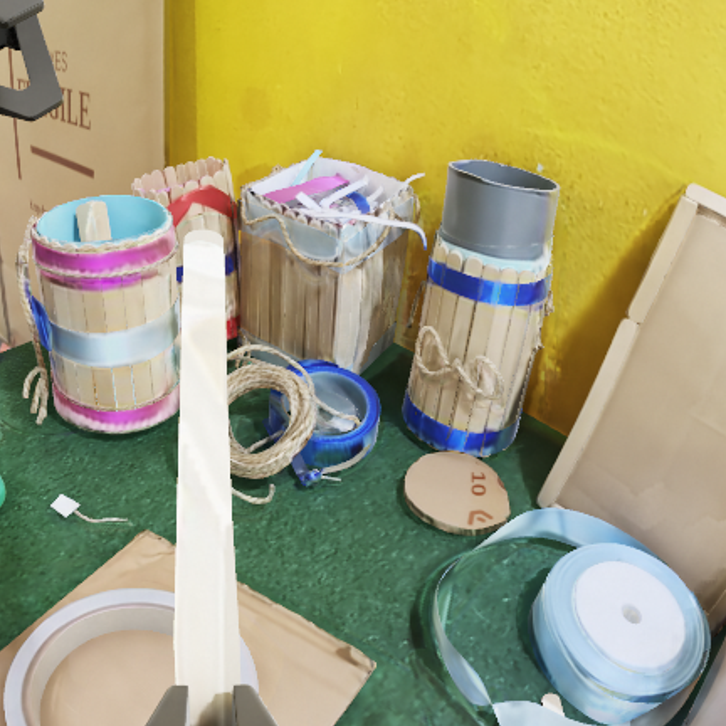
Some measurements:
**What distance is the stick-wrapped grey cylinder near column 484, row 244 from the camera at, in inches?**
about 13.0 in

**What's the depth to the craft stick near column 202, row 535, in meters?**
about 0.111 m

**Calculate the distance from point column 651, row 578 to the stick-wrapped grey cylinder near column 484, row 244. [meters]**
about 0.184 m

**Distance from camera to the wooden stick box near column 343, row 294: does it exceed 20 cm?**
yes

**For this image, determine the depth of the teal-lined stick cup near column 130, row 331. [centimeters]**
about 32.4 cm

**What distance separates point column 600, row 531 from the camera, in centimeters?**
about 32.1 cm

